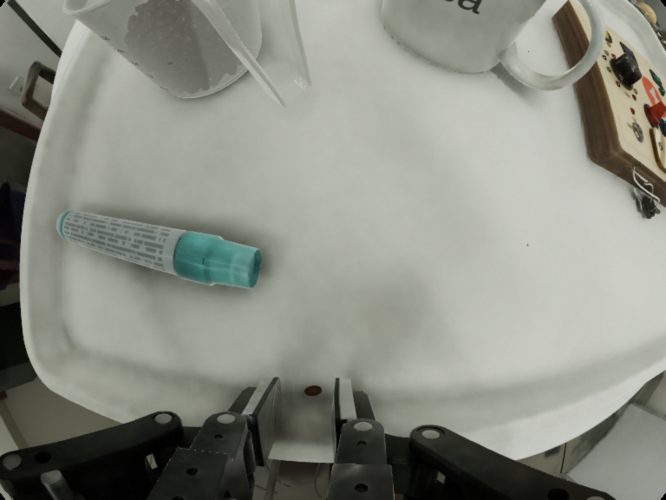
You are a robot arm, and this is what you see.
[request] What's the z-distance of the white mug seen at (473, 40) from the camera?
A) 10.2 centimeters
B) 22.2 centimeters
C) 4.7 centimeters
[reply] A
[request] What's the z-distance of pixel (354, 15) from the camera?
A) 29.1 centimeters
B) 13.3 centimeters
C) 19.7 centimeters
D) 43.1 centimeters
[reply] B
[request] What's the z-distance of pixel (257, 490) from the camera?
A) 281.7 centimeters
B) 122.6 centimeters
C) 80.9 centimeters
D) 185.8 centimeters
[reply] C
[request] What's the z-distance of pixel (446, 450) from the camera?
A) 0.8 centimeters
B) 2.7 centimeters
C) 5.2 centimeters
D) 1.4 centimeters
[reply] C
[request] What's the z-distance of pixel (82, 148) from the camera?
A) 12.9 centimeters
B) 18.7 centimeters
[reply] A
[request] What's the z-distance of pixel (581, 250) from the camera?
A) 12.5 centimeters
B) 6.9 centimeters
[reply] A
